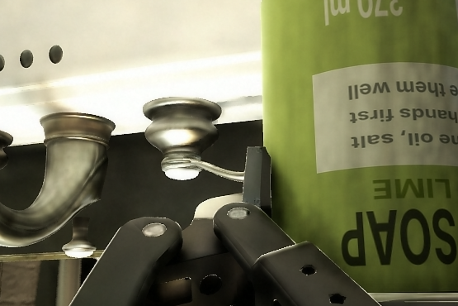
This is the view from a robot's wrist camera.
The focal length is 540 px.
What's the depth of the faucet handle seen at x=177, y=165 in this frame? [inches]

16.4 in

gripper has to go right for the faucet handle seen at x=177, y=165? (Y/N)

N

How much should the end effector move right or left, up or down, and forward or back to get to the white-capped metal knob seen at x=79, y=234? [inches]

left by 7.4 in / down by 6.9 in / forward by 8.9 in

